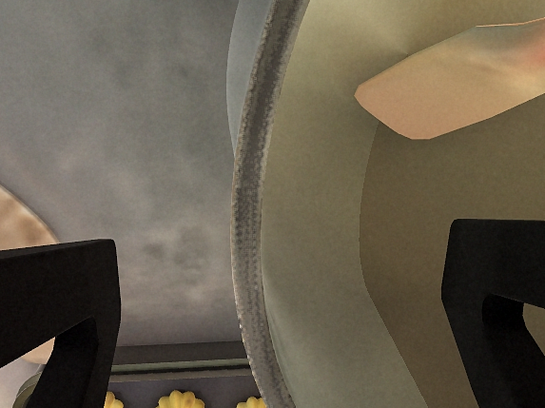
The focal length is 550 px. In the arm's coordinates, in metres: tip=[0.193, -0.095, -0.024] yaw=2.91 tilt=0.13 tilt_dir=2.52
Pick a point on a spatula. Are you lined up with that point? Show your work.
Spatula: pixel (448, 87)
Going straight down, the gripper lands at: (244, 168)
Offset right in the image ≈ 0.106 m
Offset up in the image ≈ -0.005 m (measured parallel to the ground, though from here the point appears above the landing spot)
Image right, in the arm's axes = (cos(yaw), sin(yaw)) = (cos(2.91), sin(2.91)) = (-0.973, 0.230)
Image up, in the arm's axes = (-sin(yaw), cos(yaw)) = (-0.230, -0.973)
Move = offset right × image right + offset up × image up = 0.106 × (-0.973, 0.230) + (-0.005) × (-0.230, -0.973) = (-0.102, 0.029) m
New position = tip + move = (0.193, -0.095) + (-0.102, 0.029) = (0.091, -0.066) m
Length of the move = √((-0.102)² + 0.029²) = 0.106 m
Lined up (within 0.02 m)? 0.106 ≥ 0.02, so no
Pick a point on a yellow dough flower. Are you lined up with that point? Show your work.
Yellow dough flower: pixel (173, 407)
Going straight down, the gripper lands at: (244, 168)
Offset right in the image ≈ -0.026 m
Offset up in the image ≈ -0.217 m
Image right, in the arm's axes = (cos(yaw), sin(yaw)) = (cos(2.91), sin(2.91)) = (-0.973, 0.230)
Image up, in the arm's axes = (-sin(yaw), cos(yaw)) = (-0.230, -0.973)
Move = offset right × image right + offset up × image up = -0.026 × (-0.973, 0.230) + (-0.217) × (-0.230, -0.973) = (0.075, 0.205) m
New position = tip + move = (0.193, -0.095) + (0.075, 0.205) = (0.268, 0.110) m
Length of the move = √(0.075² + 0.205²) = 0.218 m
Lined up (within 0.02 m)? 0.218 ≥ 0.02, so no
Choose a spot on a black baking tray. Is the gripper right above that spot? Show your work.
Black baking tray: pixel (223, 355)
Going straight down, the gripper lands at: (244, 168)
Offset right in the image ≈ 0.008 m (measured parallel to the ground, though from here the point appears left of the landing spot)
Offset up in the image ≈ -0.180 m
Image right, in the arm's axes = (cos(yaw), sin(yaw)) = (cos(2.91), sin(2.91)) = (-0.973, 0.230)
Image up, in the arm's axes = (-sin(yaw), cos(yaw)) = (-0.230, -0.973)
Move = offset right × image right + offset up × image up = 0.008 × (-0.973, 0.230) + (-0.180) × (-0.230, -0.973) = (0.034, 0.177) m
New position = tip + move = (0.193, -0.095) + (0.034, 0.177) = (0.227, 0.082) m
Length of the move = √(0.034² + 0.177²) = 0.180 m
Lined up (within 0.02 m)? 0.180 ≥ 0.02, so no
